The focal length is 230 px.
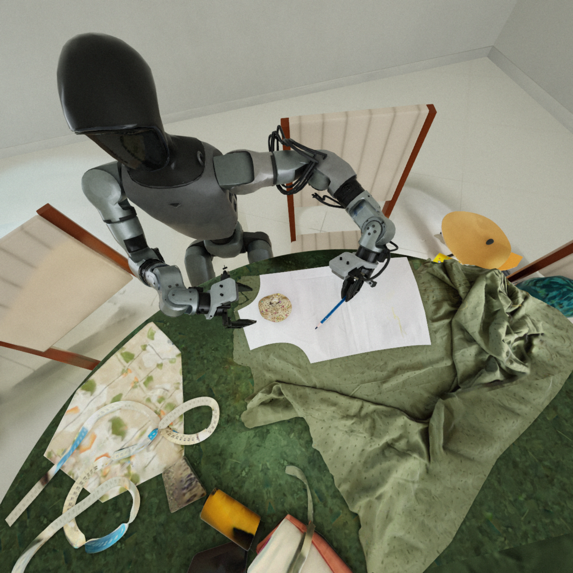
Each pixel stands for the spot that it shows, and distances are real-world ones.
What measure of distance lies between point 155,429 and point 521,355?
867 millimetres

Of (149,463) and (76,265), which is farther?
(76,265)

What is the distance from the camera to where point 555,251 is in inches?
27.47

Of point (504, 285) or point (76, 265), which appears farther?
point (76, 265)

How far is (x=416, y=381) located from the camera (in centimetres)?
54.4

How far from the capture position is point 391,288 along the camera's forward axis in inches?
25.01

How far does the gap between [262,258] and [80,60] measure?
630 millimetres

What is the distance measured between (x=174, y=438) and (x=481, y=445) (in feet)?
2.136

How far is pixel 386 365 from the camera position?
22.13 inches

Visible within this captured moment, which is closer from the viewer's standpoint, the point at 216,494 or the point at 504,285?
the point at 216,494

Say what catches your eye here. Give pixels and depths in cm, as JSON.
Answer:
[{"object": "beige dotted pincushion", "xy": [272, 307], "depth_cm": 61.4}, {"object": "cream leaf print cloth", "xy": [147, 384], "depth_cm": 58.4}, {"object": "ochre thread spool", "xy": [245, 526], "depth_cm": 42.9}, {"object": "dining chair", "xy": [47, 265], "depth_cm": 64.4}, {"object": "mottled grey-brown fabric", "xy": [188, 486], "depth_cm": 48.8}, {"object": "olive green fabric", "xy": [368, 413], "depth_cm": 52.1}]

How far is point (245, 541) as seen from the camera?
1.375 feet

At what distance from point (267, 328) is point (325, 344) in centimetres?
15.3

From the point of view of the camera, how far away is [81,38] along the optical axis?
0.900 feet

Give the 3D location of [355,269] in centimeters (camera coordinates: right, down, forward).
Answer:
(14.1, -3.5, 48.0)

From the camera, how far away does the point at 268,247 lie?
2.815 feet

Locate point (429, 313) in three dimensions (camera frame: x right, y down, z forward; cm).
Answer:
(37.1, 6.9, 60.4)

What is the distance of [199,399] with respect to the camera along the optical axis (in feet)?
1.829
